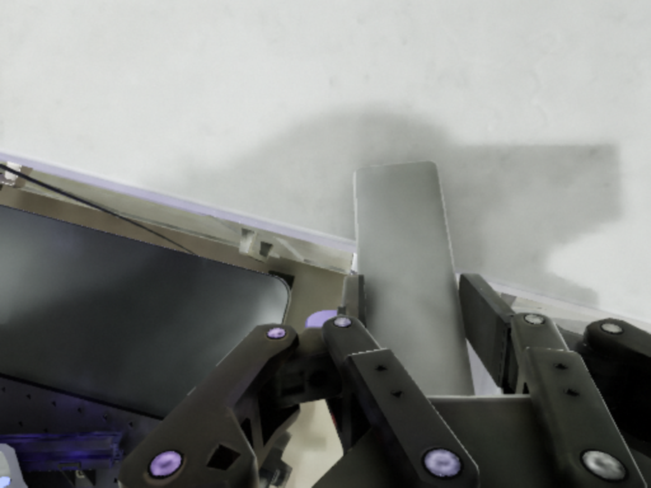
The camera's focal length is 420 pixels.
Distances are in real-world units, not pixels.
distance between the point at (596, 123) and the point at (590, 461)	21.6 cm
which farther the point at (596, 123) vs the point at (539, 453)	The point at (596, 123)
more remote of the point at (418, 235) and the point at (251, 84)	The point at (251, 84)
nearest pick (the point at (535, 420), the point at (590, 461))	The point at (590, 461)
